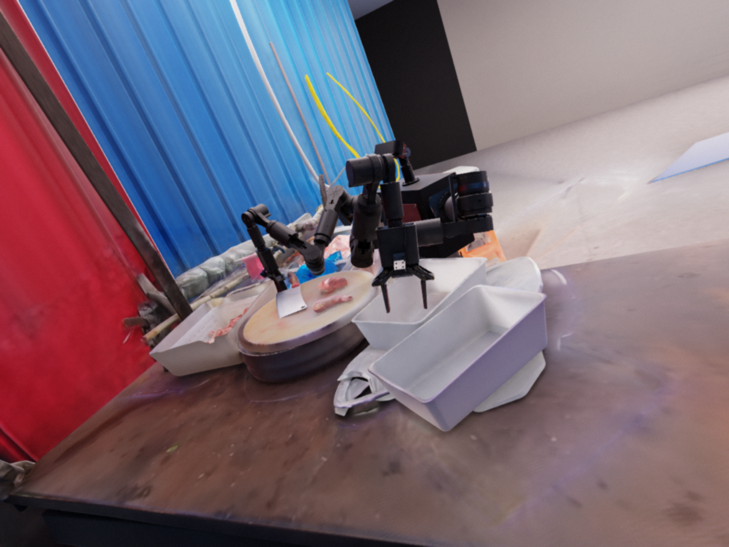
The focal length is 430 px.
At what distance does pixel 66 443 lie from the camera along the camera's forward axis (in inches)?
49.93

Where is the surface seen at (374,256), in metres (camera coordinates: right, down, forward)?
(0.056, -0.098, 2.412)

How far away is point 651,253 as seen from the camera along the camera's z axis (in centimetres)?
106.1

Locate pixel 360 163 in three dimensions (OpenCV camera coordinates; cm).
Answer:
(-0.9, -24.4, 95.2)

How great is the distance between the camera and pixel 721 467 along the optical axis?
0.54 m

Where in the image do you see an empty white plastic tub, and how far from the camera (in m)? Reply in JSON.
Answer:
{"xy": [475, 356], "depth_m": 0.927}

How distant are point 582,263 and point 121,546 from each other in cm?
140.0

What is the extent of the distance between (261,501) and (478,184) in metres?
0.91

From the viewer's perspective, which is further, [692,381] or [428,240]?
[428,240]

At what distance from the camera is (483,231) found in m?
1.17

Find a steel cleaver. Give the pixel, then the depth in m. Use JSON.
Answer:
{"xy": [283, 303], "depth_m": 1.340}

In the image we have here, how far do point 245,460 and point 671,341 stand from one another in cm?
85.3

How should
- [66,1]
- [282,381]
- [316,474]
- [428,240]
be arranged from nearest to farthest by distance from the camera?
[316,474]
[282,381]
[428,240]
[66,1]

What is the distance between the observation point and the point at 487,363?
75.5 cm

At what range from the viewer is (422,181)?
1.54 meters

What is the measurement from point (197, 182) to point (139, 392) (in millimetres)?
1180

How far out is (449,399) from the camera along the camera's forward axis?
722 millimetres

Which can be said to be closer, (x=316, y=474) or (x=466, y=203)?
(x=316, y=474)

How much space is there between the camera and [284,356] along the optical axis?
1095mm
